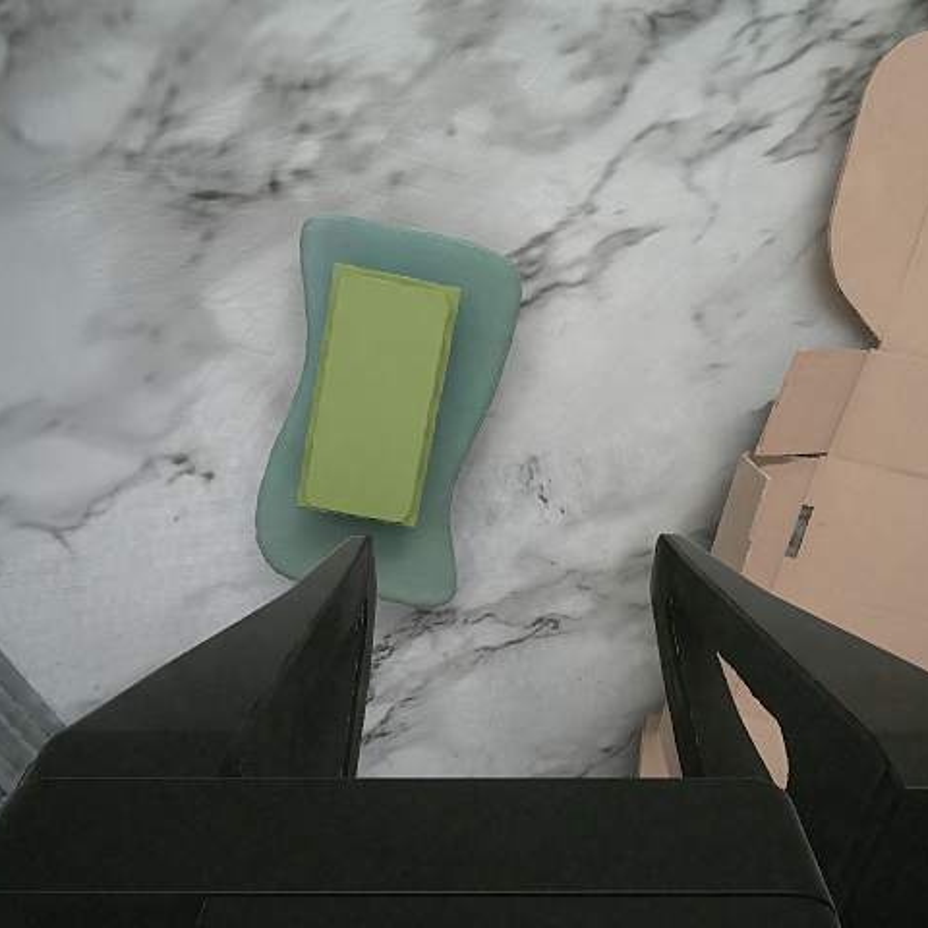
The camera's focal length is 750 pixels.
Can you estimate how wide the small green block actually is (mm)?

~32 millimetres

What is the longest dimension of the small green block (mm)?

~62 millimetres

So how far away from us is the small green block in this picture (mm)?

~188 millimetres

